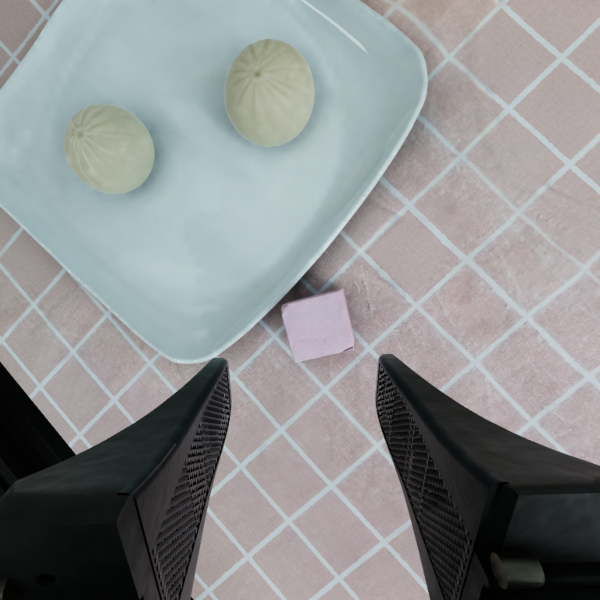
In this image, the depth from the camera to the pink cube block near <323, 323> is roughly 17.8 centimeters.
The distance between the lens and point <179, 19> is 21.7 centimeters.
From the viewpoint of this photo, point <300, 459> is 21.8 centimeters away.
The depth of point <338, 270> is 21.2 centimeters.
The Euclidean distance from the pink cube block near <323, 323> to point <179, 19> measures 22.2 centimeters.
